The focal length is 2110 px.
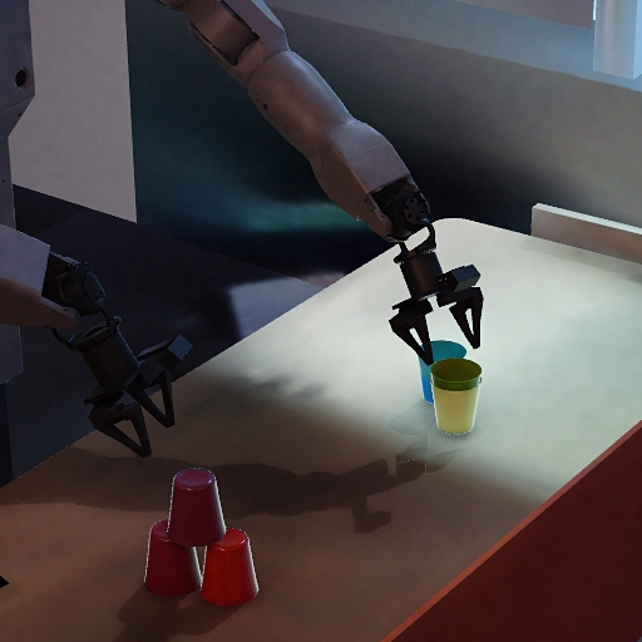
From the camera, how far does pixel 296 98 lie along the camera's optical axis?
315.9 cm

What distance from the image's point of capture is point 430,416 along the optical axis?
3.206 metres

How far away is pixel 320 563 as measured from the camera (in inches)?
111.75

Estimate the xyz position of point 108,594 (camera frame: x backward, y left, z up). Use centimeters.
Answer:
(-277.6, 27.9, -36.0)

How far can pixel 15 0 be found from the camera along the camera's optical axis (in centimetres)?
297.1

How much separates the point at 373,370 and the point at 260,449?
30.5 centimetres

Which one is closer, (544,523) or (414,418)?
(544,523)

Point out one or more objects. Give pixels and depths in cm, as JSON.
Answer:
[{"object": "red cup", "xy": [232, 562], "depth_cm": 272.8}, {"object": "yellow cup", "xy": [463, 405], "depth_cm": 312.1}, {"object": "crimson cup", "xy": [166, 574], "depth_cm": 275.9}, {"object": "magenta cup", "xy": [193, 492], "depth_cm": 269.9}, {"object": "green cup", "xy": [450, 375], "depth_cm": 317.2}]

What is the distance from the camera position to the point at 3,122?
304.6 centimetres

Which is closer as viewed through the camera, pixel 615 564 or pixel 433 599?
pixel 433 599

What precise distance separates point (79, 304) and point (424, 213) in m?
0.673

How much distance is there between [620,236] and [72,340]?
134.2 cm

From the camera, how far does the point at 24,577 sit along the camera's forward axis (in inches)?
110.88

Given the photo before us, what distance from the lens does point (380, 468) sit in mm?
3067

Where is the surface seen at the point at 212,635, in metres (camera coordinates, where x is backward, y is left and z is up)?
(-2.690, 0.138, -0.400)

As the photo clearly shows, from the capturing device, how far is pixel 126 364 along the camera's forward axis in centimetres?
266.2

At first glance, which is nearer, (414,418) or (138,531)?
(138,531)

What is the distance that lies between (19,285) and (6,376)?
685mm
